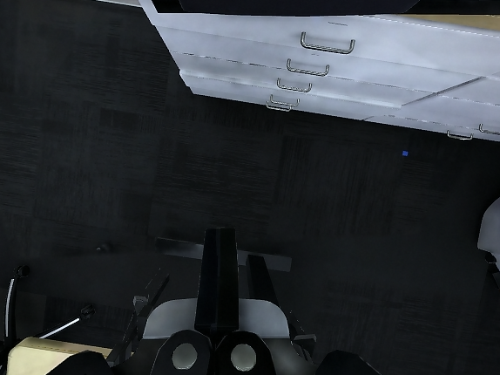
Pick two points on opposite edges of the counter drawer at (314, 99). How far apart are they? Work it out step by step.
True size ≈ 75.6 cm
Endpoints: (182, 79), (391, 112)
Apparent size = √((391 - 182)² + (112 - 79)²) = 212 px
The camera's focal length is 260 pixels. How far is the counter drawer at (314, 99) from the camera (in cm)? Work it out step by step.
Distance from the camera = focal length · true size / apparent size = 260 · 75.6 / 212 = 92.7 cm
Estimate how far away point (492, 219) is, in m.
1.183
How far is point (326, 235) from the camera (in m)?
1.287
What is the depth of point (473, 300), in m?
1.295
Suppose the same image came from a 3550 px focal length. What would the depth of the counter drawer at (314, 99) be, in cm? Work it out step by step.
Distance from the camera = focal length · true size / apparent size = 3550 · 75.6 / 212 = 1265.9 cm
